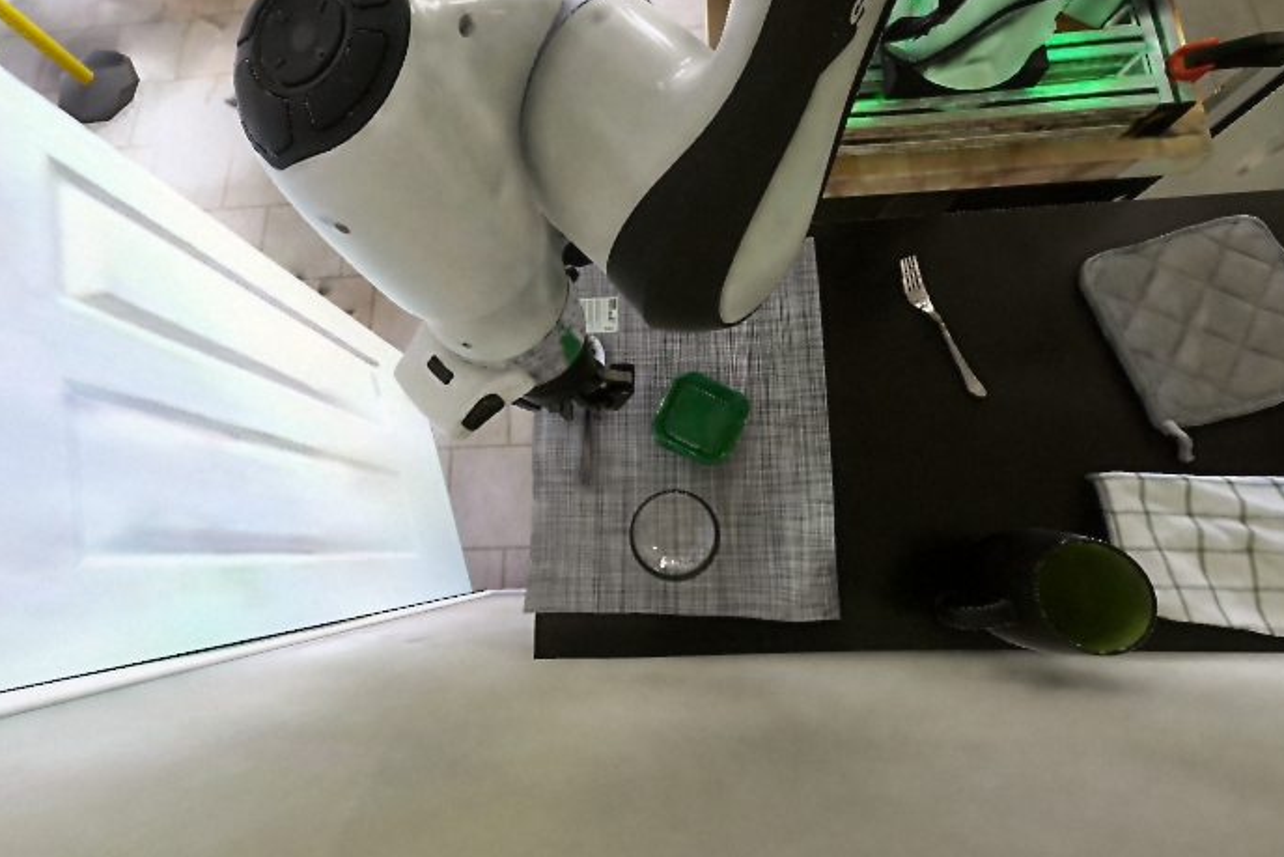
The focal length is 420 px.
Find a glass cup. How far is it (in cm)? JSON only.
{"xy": [680, 525], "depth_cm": 45.1}
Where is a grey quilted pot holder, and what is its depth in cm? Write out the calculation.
Pixel: (1199, 314)
Edges: (1166, 235), (1261, 408)
Size in the image = √((1261 − 1166)² + (408 − 235)²) = 197 px
Actual size ≈ 21.1 cm
Depth = focal length × actual size ÷ size in the image = 420 × 21.1 ÷ 197 = 45.0 cm
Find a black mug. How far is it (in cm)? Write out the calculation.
Pixel: (1111, 590)
Edges: (1036, 649), (1065, 532)
Size in the image = √((1065 − 1036)² + (649 − 532)²) = 121 px
Actual size ≈ 9.9 cm
Depth = focal length × actual size ÷ size in the image = 420 × 9.9 ÷ 121 = 34.4 cm
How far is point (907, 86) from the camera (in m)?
0.499
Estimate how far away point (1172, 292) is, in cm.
45.9
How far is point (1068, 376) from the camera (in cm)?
46.1
